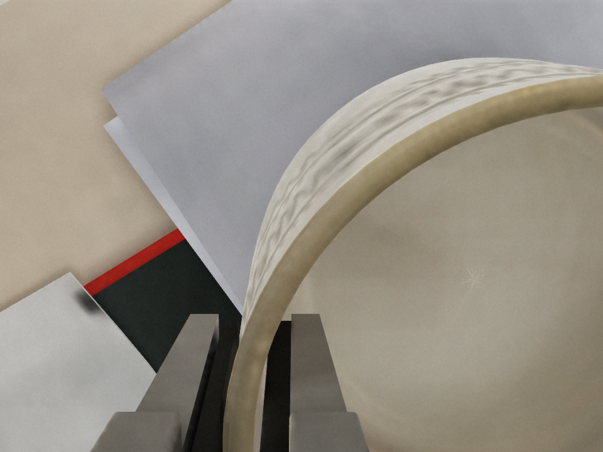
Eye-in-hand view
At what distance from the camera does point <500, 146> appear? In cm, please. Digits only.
18.1
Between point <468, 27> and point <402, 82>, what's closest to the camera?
point <402, 82>
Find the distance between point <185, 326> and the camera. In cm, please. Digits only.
13.3
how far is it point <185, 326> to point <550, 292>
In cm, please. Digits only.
8.4
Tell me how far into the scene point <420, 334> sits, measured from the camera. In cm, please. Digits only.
18.9
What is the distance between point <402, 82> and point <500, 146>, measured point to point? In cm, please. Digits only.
3.5
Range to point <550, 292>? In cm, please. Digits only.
18.7
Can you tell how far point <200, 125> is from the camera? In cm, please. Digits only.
21.3
